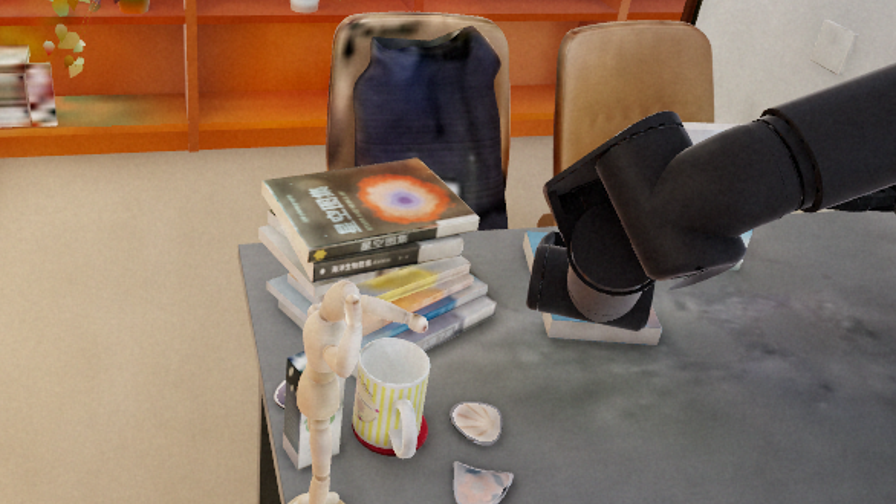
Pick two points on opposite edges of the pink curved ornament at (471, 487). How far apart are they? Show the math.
Actual span ≈ 5.3 cm
Edges: (454, 484), (504, 495)
Span in the image = √((504 − 454)² + (495 − 484)²) = 51 px
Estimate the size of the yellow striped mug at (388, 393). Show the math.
Actual span ≈ 12.0 cm
Edges: (380, 447), (398, 339)
Span in the image = √((398 − 380)² + (447 − 339)²) = 109 px
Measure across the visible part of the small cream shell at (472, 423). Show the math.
Actual span ≈ 5.9 cm
Edges: (452, 423), (502, 423)
Span in the image = 502 − 452 = 50 px
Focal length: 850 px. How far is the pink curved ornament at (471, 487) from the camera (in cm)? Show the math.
Distance = focal length × actual span / span in the image = 850 × 5.3 / 51 = 88.3 cm
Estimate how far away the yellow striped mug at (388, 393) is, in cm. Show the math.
Distance = focal length × actual span / span in the image = 850 × 12.0 / 109 = 93.6 cm
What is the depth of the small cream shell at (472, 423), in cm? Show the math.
Distance = focal length × actual span / span in the image = 850 × 5.9 / 50 = 100.3 cm
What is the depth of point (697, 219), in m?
0.637
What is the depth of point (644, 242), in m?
0.669
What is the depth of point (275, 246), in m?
1.125
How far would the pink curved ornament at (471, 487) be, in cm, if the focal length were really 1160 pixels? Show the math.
Distance = focal length × actual span / span in the image = 1160 × 5.3 / 51 = 120.5 cm
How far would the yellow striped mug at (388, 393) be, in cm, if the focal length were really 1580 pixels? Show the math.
Distance = focal length × actual span / span in the image = 1580 × 12.0 / 109 = 173.9 cm
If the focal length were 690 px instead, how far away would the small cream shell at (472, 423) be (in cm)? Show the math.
Distance = focal length × actual span / span in the image = 690 × 5.9 / 50 = 81.4 cm
